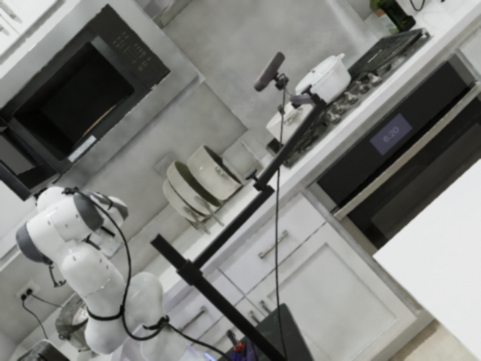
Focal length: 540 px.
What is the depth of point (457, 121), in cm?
210.4
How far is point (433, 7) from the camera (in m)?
2.498
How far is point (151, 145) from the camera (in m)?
2.661
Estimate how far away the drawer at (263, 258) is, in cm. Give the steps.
Actual span ≈ 16.1 cm
Opposite edges: (246, 240), (273, 269)
Apparent span = √((273 − 246)² + (269 − 240)²) = 40 px
Depth = focal length × actual span / apparent span = 540 × 16.1 / 40 = 217.3 cm
